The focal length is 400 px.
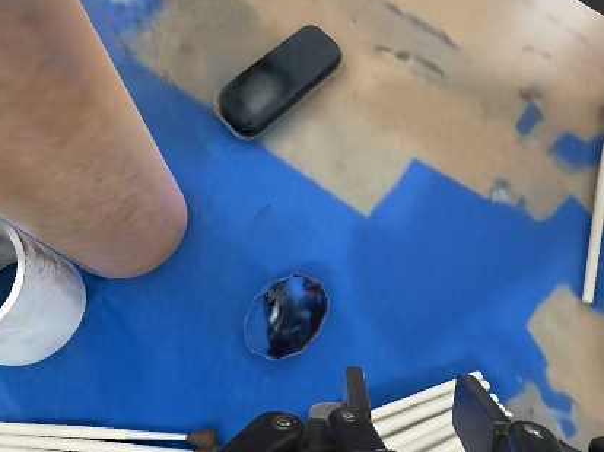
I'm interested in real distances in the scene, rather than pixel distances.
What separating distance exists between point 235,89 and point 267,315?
0.198 meters

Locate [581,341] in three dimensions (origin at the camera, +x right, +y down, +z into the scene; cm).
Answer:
(20.4, 8.6, 28.8)

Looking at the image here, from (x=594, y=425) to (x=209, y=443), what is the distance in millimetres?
261

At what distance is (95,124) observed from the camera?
0.592 ft

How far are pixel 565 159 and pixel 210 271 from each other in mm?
308

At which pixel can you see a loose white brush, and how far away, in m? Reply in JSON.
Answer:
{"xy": [597, 216], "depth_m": 0.320}

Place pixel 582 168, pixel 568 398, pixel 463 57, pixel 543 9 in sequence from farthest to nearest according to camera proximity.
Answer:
pixel 543 9
pixel 463 57
pixel 582 168
pixel 568 398

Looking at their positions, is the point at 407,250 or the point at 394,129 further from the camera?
the point at 394,129

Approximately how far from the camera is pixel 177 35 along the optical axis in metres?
0.392

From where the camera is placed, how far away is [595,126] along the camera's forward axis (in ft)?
1.192

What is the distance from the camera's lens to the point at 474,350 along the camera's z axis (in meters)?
0.284

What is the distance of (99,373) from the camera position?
26.9cm

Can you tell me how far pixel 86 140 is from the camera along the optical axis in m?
0.179

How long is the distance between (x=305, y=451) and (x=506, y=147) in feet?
1.083

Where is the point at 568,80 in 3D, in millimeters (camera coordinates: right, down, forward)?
(241, -129, 382)

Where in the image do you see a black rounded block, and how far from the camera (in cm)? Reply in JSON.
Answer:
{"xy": [282, 75], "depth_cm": 35.5}

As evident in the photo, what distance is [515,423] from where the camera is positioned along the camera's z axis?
108 mm

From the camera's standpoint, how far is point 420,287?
302 mm

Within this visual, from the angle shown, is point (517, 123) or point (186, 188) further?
point (517, 123)
